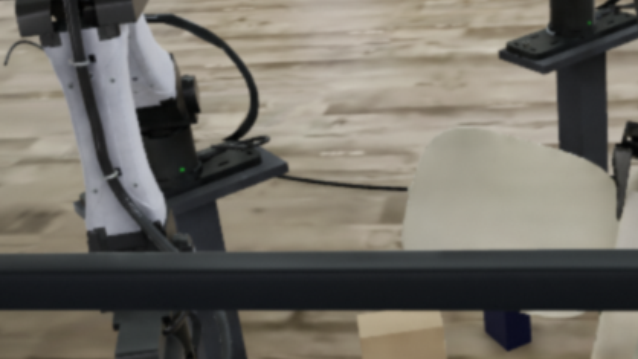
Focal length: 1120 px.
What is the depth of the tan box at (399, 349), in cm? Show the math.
Physical span ≈ 11.1 cm
Edge pixels: (361, 354), (445, 343)
Span in the image = √((445 − 361)² + (354 − 343)²) = 85 px
Depth = focal length × physical span ÷ span in the image = 1120 × 11.1 ÷ 85 = 146.3 cm
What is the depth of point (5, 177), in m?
2.23
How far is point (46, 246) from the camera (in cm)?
195.3
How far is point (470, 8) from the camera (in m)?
2.92
